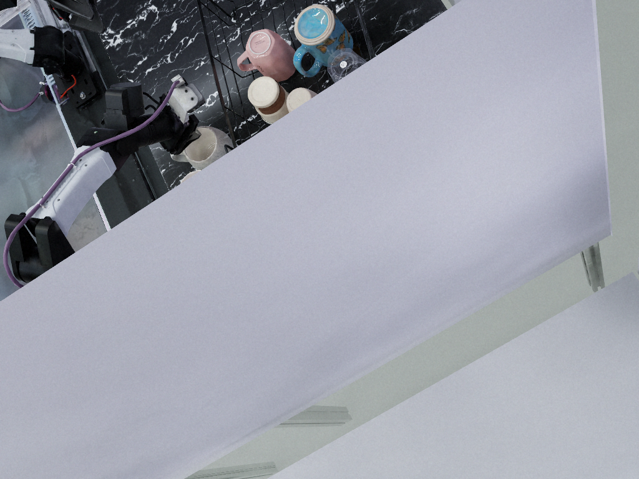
(1) How far does the camera sit from the blue cup located at [320, 32] (m)?
Solution: about 1.55 m
(2) What margin of depth does the point at [193, 428] have over the point at [163, 370] (m)?
Solution: about 0.35 m
(3) I'm trying to figure out if the point at [395, 315] or the point at [146, 158] is closer to the camera. Which?
Solution: the point at [395, 315]
(4) Need the camera-distance difference: the black wire dish rack located at [203, 24] minus the point at [501, 184]. [m]
Solution: about 0.65 m
(5) The point at [287, 13] — depth (m)?
Solution: about 1.75 m
(6) Work out how far the point at [316, 29] is from the camera's viewpoint. [m]
Solution: about 1.56 m
(7) Estimate the distance that separates the black wire dish rack located at [203, 24] and the blue cup located at [320, 32]. [m]
Solution: about 0.25 m
